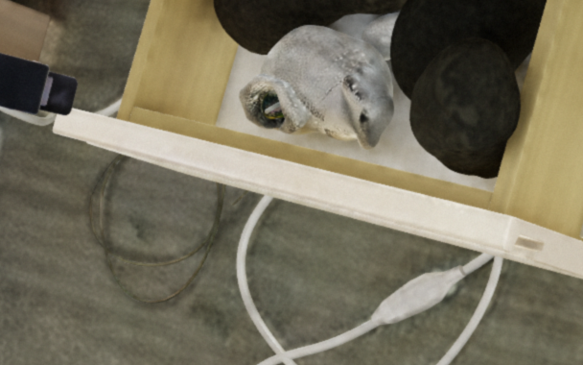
Query: Pick the farther one: the point at (374, 118) or the point at (174, 305).
1) the point at (374, 118)
2) the point at (174, 305)
Result: 2
Query: From the point at (374, 118), how far is the point at (174, 305)?
1) 14.4 ft
2) 31.2 ft
3) 6.6 ft
4) 3.1 ft
Result: 4
Query: does the point at (311, 133) sit closer to the lens than the point at (105, 62) does
1) No
2) Yes
Result: 2
Query: Camera-to-point at (202, 204) range?
1) 6.9 ft
2) 11.9 ft
Result: 1
Query: Of the point at (109, 232) and the point at (355, 171), which sits deeper in the scene?
1) the point at (109, 232)
2) the point at (355, 171)
Result: 1
